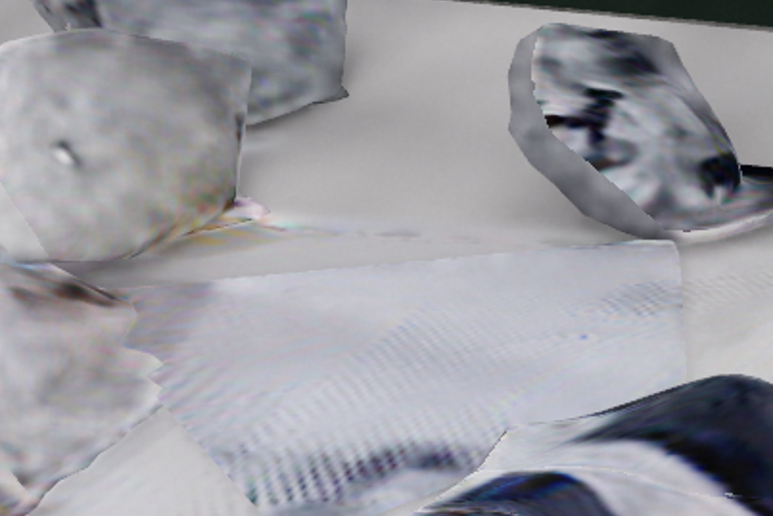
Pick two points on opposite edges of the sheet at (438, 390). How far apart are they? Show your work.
Real size ≈ 34.4 cm
Endpoints: (172, 415), (686, 367)
Apparent size = √((686 − 172)² + (415 − 367)²) = 516 px
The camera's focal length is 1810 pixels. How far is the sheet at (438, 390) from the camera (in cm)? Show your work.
Depth = focal length × real size / apparent size = 1810 × 34.4 / 516 = 120.7 cm
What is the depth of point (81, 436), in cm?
123.2
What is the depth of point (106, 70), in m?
1.450
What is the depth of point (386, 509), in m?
1.098
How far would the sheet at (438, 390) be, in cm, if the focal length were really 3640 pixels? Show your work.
Depth = focal length × real size / apparent size = 3640 × 34.4 / 516 = 242.7 cm
